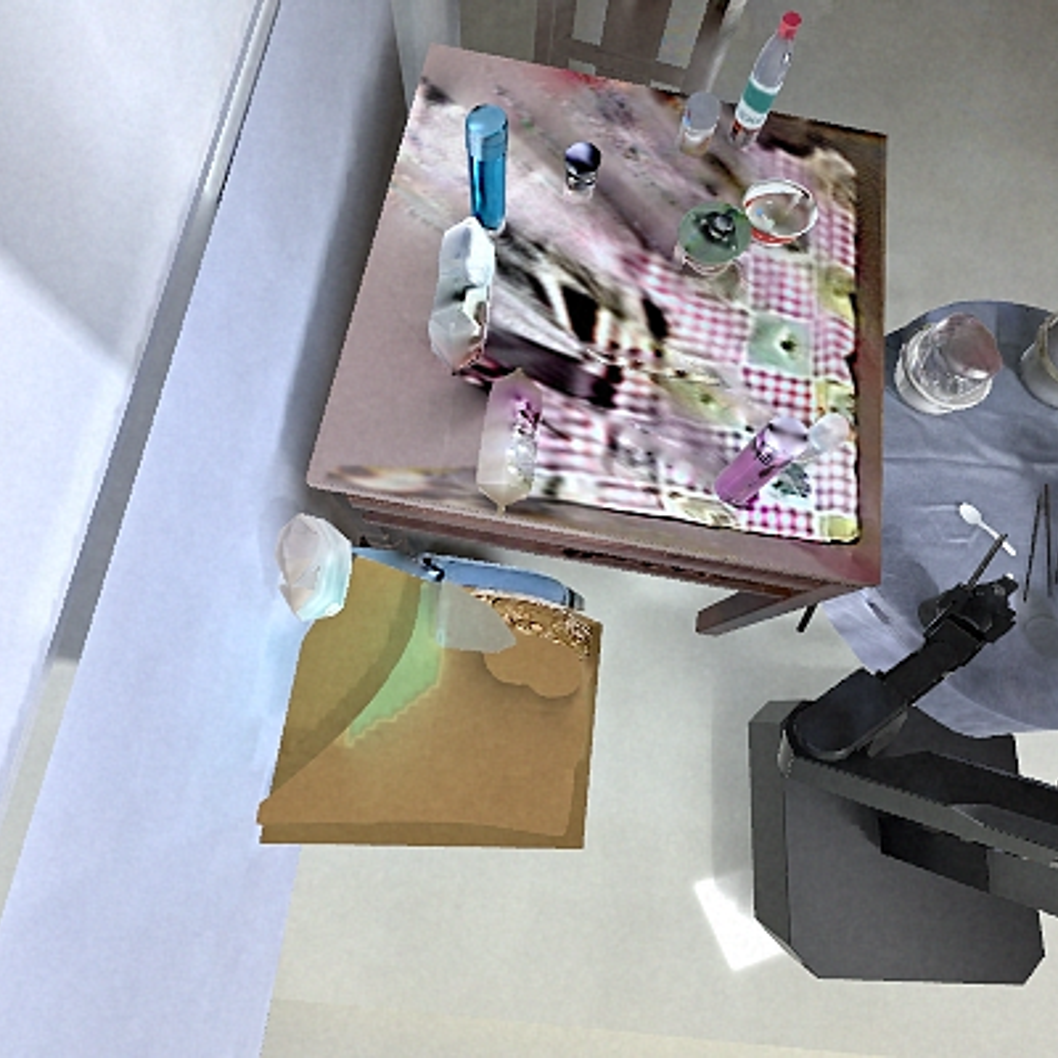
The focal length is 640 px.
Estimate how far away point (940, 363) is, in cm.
128.6
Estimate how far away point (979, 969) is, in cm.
146.9
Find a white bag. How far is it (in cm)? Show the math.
Position in the image: (461, 318)
Opposite edges: (451, 369), (475, 217)
Size in the image = sqrt((475 - 451)^2 + (369 - 217)^2) = 154 px
Real size ≈ 26.6 cm
Depth = focal length * real size / size in the image = 640 * 26.6 / 154 = 110.5 cm
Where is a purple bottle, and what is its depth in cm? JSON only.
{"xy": [763, 461], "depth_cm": 93.3}
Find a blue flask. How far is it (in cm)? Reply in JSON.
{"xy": [490, 165], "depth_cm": 105.0}
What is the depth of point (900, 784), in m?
0.861
